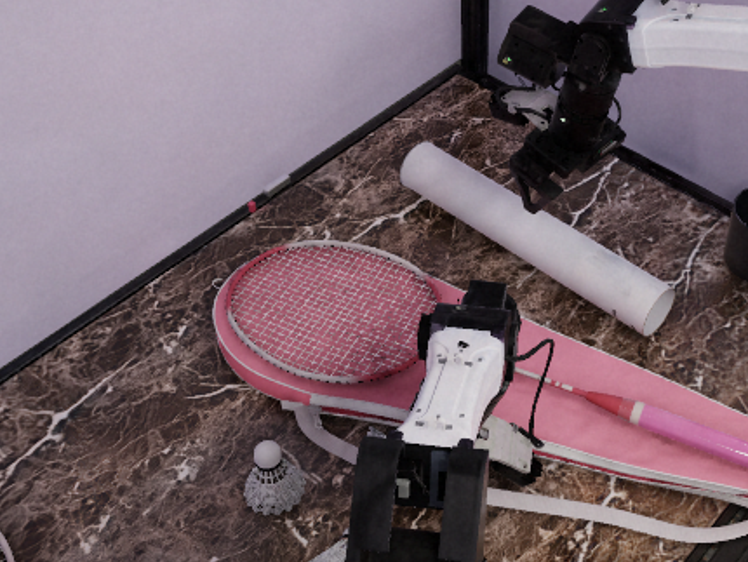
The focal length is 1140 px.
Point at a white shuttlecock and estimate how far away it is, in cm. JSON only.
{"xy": [267, 453], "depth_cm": 112.7}
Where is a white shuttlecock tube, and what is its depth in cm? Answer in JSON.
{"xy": [550, 244], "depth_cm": 137.5}
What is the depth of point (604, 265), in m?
1.346
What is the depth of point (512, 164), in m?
1.259
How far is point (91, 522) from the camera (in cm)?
114.7
